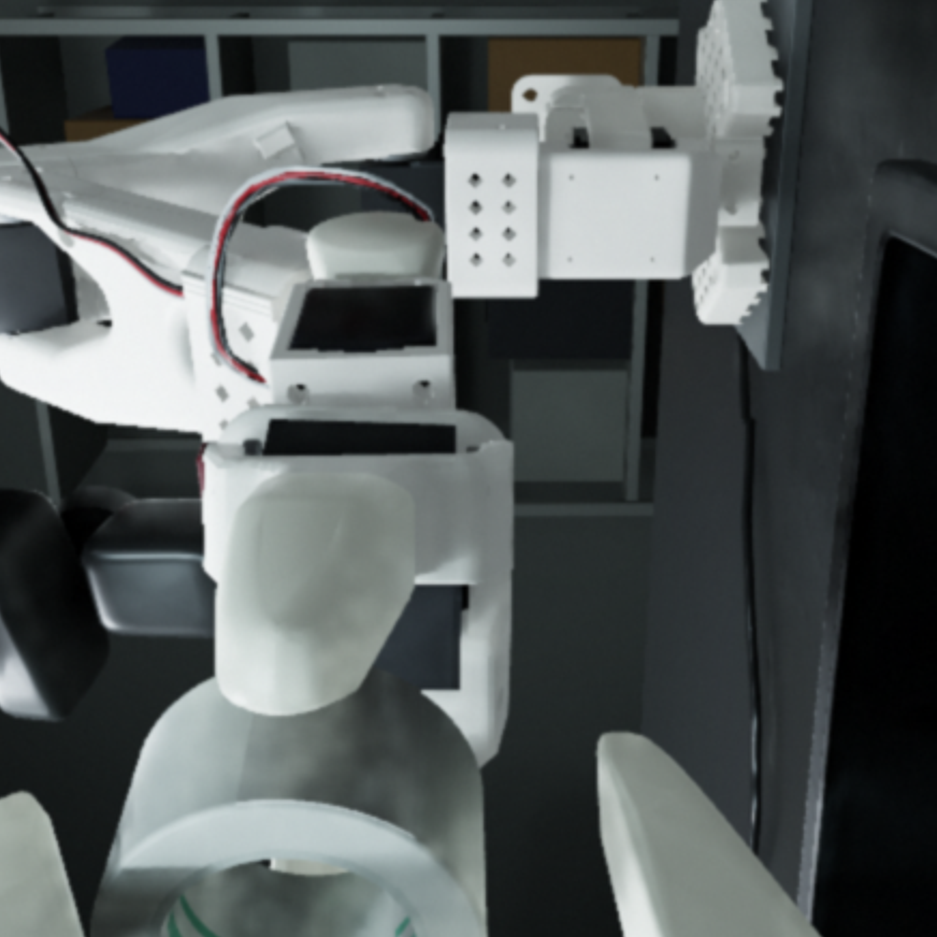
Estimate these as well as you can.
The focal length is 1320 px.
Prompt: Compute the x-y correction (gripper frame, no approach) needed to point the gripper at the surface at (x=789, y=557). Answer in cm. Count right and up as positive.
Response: (+10.0, -11.7)

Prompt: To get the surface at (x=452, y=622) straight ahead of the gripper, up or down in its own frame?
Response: down

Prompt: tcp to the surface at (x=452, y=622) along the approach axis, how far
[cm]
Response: 4.8

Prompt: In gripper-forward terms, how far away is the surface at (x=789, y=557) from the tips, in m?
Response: 0.252

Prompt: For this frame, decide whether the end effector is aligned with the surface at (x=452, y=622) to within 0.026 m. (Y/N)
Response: Y

